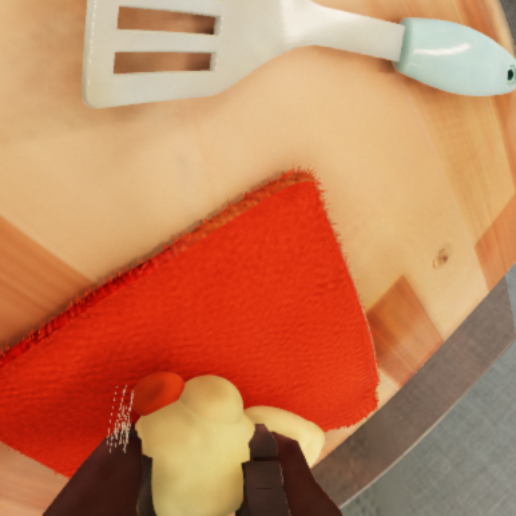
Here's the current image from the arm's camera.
Input: Fingertips: closer than 16 centimetres to the slotted spatula at (437,50)? Reply YES or NO.
Output: YES.
